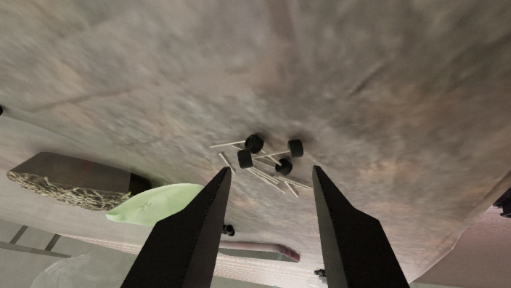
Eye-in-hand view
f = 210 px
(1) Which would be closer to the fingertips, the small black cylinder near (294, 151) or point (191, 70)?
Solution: small black cylinder near (294, 151)
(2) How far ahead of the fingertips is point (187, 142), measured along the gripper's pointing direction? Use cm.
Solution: 3.2
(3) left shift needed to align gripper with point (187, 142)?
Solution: yes
